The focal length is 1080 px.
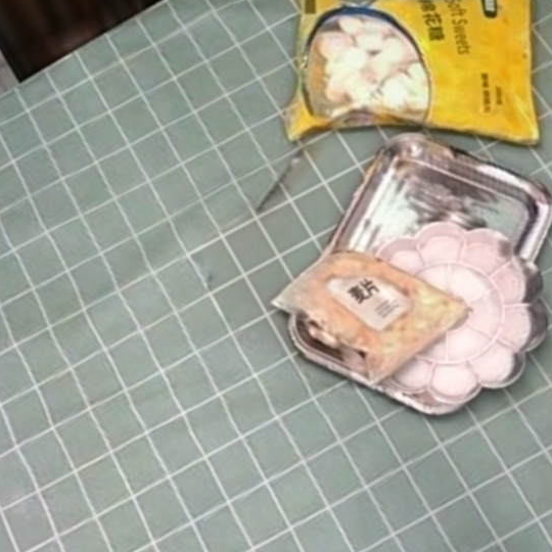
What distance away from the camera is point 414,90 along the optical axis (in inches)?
41.94

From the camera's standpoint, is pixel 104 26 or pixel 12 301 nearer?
pixel 12 301

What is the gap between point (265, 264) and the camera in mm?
1049

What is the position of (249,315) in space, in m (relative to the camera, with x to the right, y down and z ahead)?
(-0.025, 0.037, 1.032)

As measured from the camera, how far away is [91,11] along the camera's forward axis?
1556 millimetres

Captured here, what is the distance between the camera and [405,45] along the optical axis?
1.082m

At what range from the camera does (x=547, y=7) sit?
3.677 feet

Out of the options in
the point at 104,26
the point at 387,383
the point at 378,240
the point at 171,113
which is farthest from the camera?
the point at 104,26

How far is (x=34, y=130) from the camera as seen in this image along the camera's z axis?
3.702ft

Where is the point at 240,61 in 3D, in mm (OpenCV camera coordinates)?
(-37, -225, 1134)

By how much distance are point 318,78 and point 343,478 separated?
398mm

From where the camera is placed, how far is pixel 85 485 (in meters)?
0.988

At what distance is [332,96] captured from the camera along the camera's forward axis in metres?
1.075

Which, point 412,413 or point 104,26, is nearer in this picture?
point 412,413

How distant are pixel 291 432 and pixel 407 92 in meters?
0.351

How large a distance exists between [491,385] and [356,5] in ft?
1.383

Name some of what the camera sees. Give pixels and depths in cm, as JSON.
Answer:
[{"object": "pink flower-shaped plate", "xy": [444, 266], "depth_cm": 102.0}]

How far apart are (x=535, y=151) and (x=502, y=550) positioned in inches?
15.08
